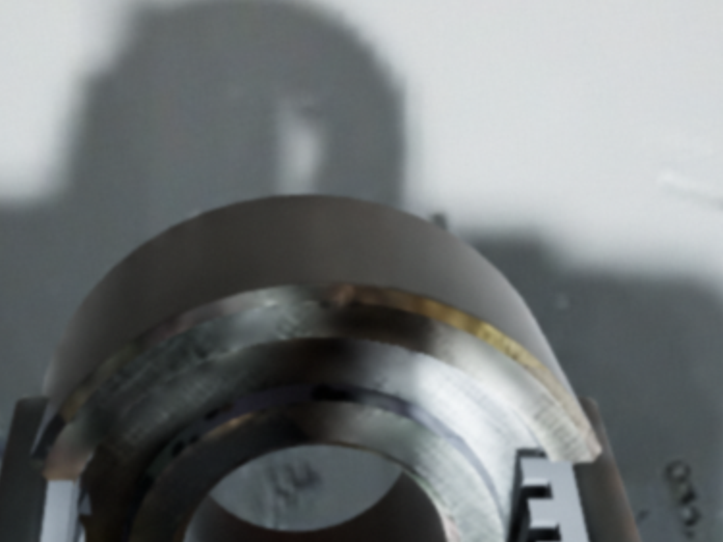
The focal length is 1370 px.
The surface at (309,533) — depth? Measure in inches.

5.4

What distance is the surface at (166,406) from the camera at? Measure in inches.

4.2

What's the camera's distance to the surface at (145,438)? Measure in inches.

4.3

What distance is the surface at (110,402) from the camera at? Measure in inches.

4.1

I want to know how far the surface at (255,527) is from the camera. Measure in inches.

5.3

what's the real distance the surface at (459,299) to the surface at (428,535)
Measure in inches.

1.0

